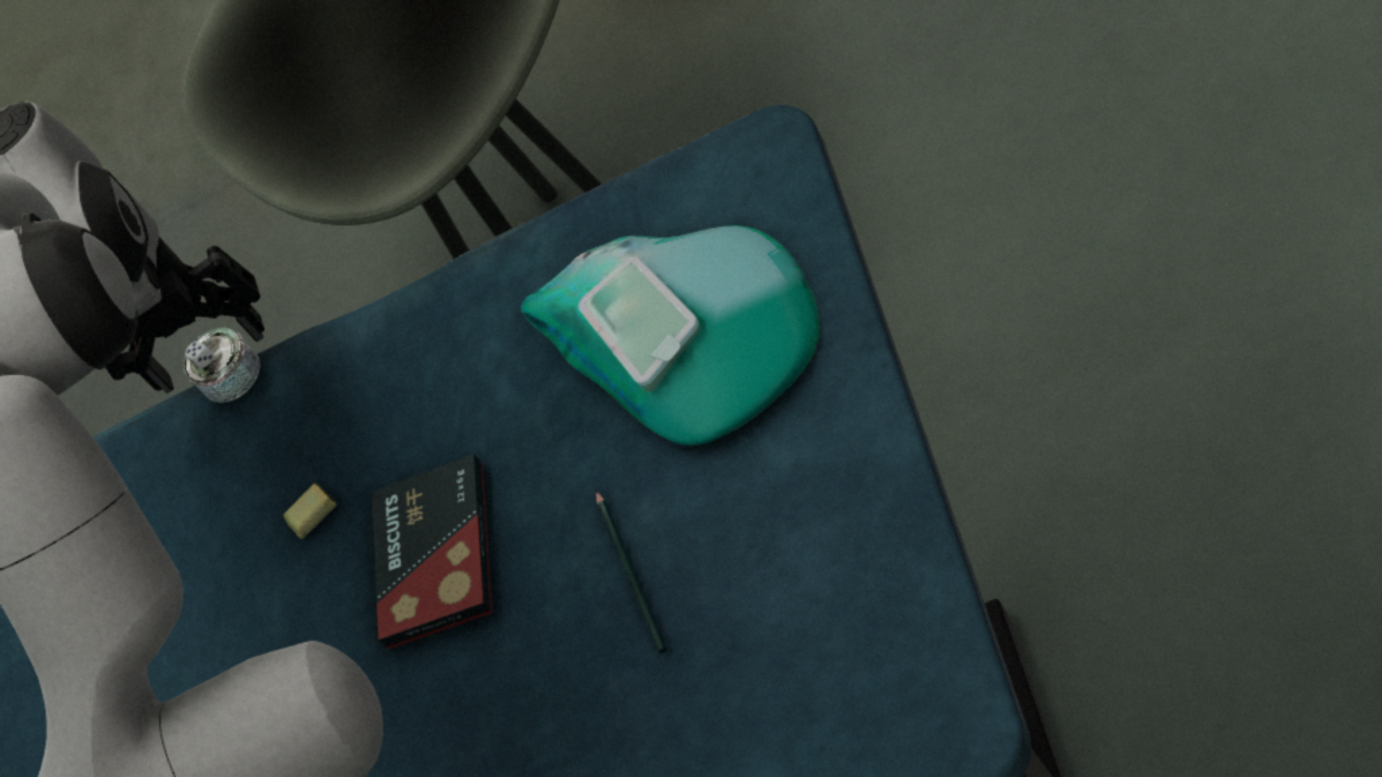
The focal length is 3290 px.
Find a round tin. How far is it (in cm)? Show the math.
Location: (240, 386)
Edges: (210, 399), (257, 355)
Span in the image = sqrt((257 - 210)^2 + (399 - 355)^2) = 64 px
Actual span ≈ 5.6 cm
Depth = focal length * actual span / span in the image = 3290 * 5.6 / 64 = 287.9 cm
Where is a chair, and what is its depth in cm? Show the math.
Location: (382, 132)
Edges: (190, 129), (547, 129)
Span in the image = 547 - 190 = 357 px
Actual span ≈ 39.6 cm
Depth = focal length * actual span / span in the image = 3290 * 39.6 / 357 = 364.9 cm
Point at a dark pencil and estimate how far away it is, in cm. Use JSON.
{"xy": [652, 621], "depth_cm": 255.9}
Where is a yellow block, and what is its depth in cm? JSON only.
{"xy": [315, 513], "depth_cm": 275.1}
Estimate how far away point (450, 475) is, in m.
2.709
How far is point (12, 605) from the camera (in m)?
2.141
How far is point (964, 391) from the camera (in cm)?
347.2
